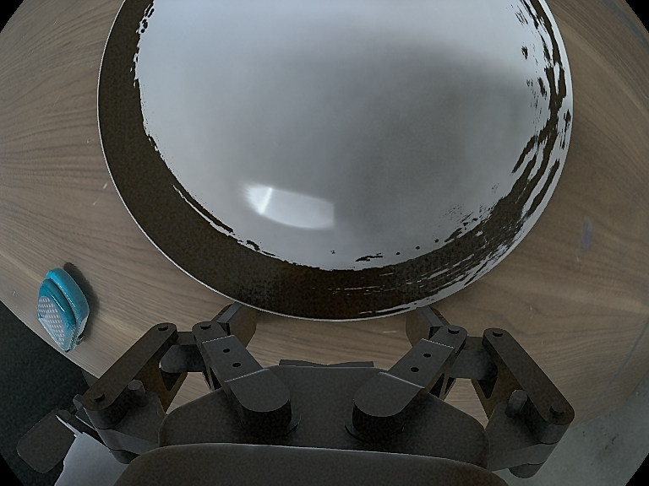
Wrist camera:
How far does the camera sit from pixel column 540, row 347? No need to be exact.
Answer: ~15cm.
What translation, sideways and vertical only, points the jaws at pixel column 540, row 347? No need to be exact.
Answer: 17cm to the right; 5cm down.
